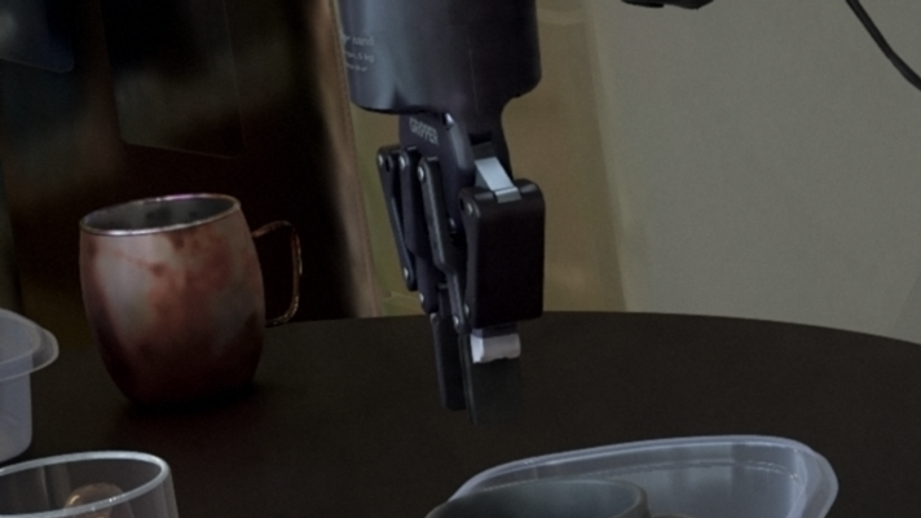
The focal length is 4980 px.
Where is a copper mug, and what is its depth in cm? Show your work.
Location: (183, 277)
Edge pixels: (85, 309), (301, 287)
Size in the image = sqrt((301 - 85)^2 + (309 - 287)^2) = 217 px
Physical size ≈ 12.2 cm
Distance = focal length * physical size / size in the image = 4980 * 12.2 / 217 = 280.0 cm
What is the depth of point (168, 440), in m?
2.585
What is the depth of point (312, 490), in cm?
244.9
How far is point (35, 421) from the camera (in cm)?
266.6
